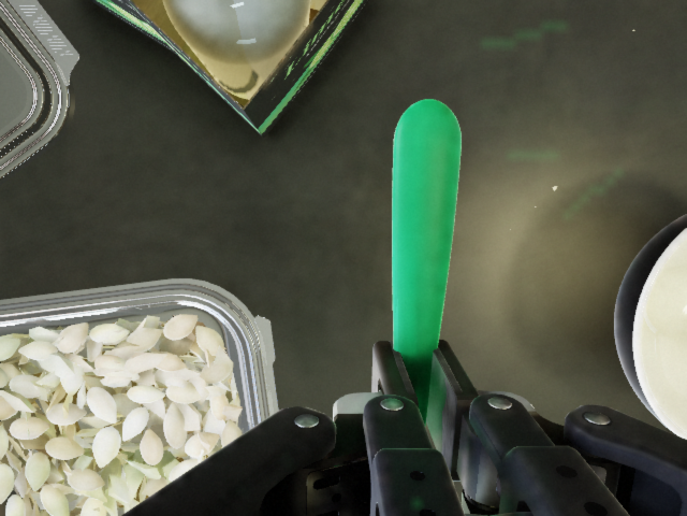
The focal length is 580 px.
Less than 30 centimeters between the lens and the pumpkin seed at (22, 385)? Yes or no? yes
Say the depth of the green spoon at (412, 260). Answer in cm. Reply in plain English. Relative to the camera, the green spoon at (412, 260) sits at a depth of 14.9 centimeters.
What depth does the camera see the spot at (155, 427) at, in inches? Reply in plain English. Looking through the camera, the spot at (155, 427) is about 10.4 inches away.
